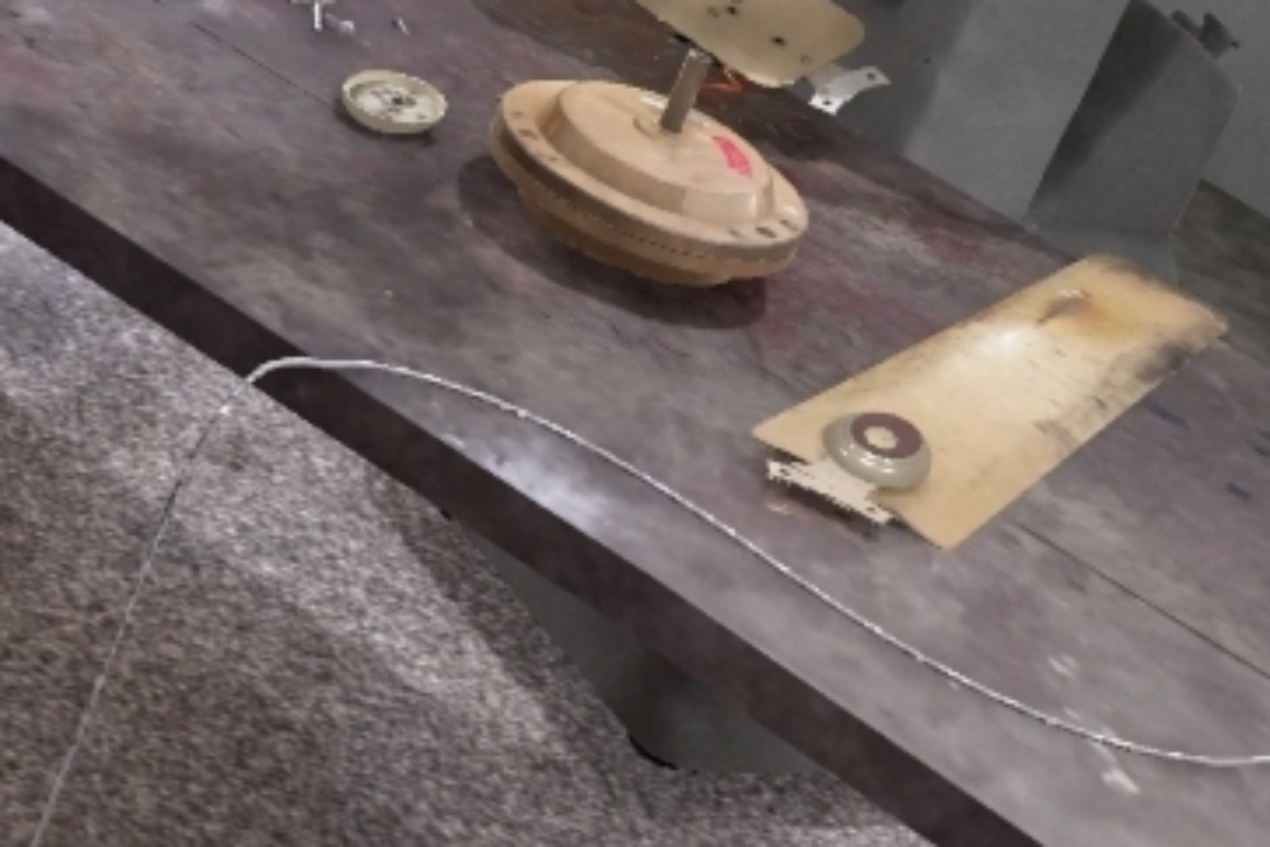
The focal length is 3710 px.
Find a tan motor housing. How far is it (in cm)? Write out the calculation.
Position in the image: (739, 215)
Edge pixels: (521, 200), (762, 158)
Size in the image = √((762 − 521)² + (200 − 158)²) = 245 px
Actual size ≈ 15.1 cm
Depth = focal length × actual size / size in the image = 3710 × 15.1 / 245 = 228.7 cm
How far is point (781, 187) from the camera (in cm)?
223.6
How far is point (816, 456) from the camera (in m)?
2.05
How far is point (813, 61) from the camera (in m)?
2.48
